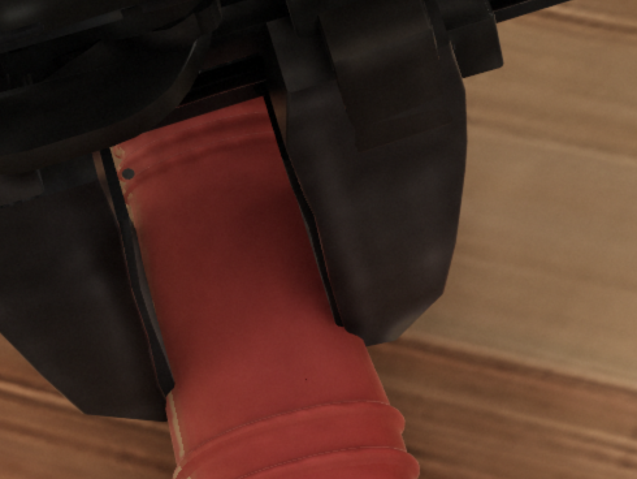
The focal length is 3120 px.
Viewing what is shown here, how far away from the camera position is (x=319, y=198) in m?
0.296

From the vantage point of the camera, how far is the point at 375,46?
0.279 m

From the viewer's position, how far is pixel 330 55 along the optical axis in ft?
0.917

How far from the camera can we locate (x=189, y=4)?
27.2 centimetres

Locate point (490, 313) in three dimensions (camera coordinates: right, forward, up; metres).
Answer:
(0.019, 0.352, -0.008)

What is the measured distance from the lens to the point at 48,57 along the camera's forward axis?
0.276 metres

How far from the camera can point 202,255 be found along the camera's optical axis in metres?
0.325

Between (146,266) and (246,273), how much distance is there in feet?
0.040

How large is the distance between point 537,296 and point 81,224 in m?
0.079

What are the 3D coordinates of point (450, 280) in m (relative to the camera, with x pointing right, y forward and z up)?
(0.015, 0.355, -0.005)

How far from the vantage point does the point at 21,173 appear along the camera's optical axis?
0.919 ft

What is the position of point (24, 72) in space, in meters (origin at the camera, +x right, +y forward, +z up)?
(-0.026, 0.276, 0.015)

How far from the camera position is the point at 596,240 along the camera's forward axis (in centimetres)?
35.5

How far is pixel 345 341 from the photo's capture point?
318 millimetres
